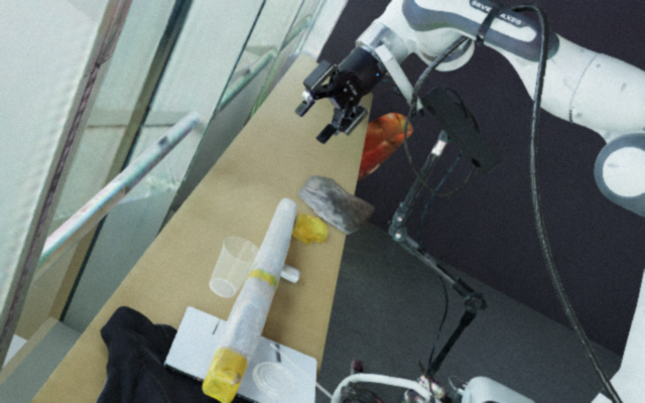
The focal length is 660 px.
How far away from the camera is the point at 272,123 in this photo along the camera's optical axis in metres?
2.525

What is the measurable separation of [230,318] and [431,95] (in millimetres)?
590

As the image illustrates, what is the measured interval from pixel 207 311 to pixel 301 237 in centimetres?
51.6

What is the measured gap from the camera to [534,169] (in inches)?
36.53

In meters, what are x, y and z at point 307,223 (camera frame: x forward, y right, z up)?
(1.909, -0.042, -0.063)

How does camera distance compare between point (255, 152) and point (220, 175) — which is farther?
point (255, 152)

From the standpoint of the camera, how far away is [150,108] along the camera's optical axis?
5.898ft

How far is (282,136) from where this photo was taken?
2462mm

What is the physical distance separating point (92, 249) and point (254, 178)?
53.7 cm

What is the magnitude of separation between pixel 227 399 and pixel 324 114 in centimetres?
191.4

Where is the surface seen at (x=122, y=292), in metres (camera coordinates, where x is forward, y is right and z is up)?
(1.328, -0.404, -0.184)

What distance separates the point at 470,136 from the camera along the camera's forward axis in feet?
3.715

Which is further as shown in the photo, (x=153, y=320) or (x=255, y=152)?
(x=255, y=152)

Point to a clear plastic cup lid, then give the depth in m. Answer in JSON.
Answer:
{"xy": [284, 384], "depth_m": 1.289}

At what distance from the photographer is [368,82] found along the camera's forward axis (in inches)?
45.49

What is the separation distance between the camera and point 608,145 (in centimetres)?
91.8

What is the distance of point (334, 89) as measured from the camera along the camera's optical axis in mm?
1149

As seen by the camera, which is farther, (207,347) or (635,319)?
(207,347)

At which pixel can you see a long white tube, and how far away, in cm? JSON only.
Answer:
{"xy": [246, 314], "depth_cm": 133.1}
